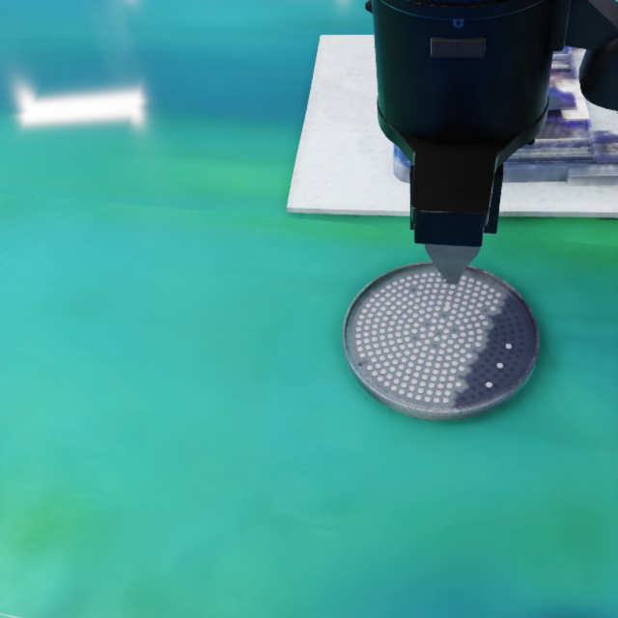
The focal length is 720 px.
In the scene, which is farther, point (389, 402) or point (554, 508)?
point (389, 402)

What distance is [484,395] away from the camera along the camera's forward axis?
0.35 m

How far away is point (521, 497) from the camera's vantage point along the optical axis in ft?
1.04

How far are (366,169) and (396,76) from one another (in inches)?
8.37

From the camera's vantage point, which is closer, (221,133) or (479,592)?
(479,592)

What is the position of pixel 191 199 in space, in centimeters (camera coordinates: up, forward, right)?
(7.4, 48.0, -7.9)

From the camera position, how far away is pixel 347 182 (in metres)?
0.47

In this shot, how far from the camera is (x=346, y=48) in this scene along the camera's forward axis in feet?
1.89

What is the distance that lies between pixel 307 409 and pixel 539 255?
0.16 m

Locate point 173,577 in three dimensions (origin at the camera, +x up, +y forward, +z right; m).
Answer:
(-0.116, 0.310, -0.059)

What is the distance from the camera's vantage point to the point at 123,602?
1.002 feet

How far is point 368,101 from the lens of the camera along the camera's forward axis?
0.52 metres

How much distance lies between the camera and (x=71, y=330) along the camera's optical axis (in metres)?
0.41

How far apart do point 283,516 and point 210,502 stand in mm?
35

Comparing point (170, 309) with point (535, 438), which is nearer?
point (535, 438)

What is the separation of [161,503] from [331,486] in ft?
0.26

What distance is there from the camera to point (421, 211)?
24.5cm
